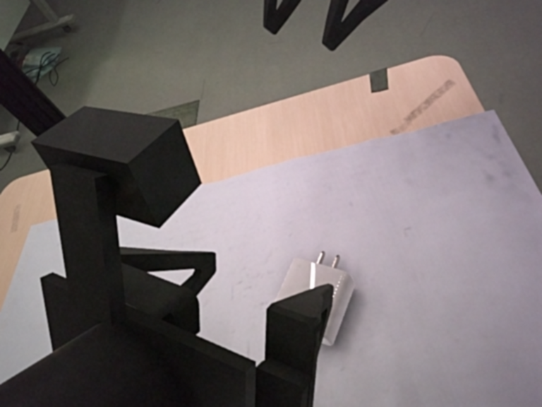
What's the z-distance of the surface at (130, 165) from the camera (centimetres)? 11 cm
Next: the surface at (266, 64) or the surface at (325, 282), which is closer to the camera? The surface at (325, 282)
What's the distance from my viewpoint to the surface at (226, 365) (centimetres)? 13 cm
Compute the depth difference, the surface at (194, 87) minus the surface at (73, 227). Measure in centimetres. 160 cm
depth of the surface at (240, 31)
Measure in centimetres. 187 cm
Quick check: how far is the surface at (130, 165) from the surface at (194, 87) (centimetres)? 171 cm
